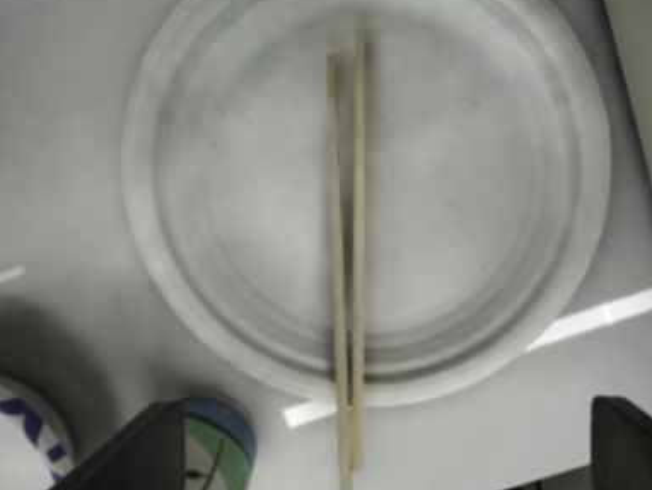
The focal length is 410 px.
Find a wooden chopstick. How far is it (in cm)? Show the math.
Pixel: (357, 313)
Edges: (357, 472), (359, 34)
Apparent size = √((359 − 357)² + (472 − 34)²) = 438 px
True size ≈ 21.1 cm
Distance = focal length × true size / apparent size = 410 × 21.1 / 438 = 19.8 cm
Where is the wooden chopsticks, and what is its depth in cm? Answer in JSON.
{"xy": [331, 60], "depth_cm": 19.7}
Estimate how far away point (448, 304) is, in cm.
21.9
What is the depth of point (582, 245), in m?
0.19
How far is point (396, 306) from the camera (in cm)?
22.0
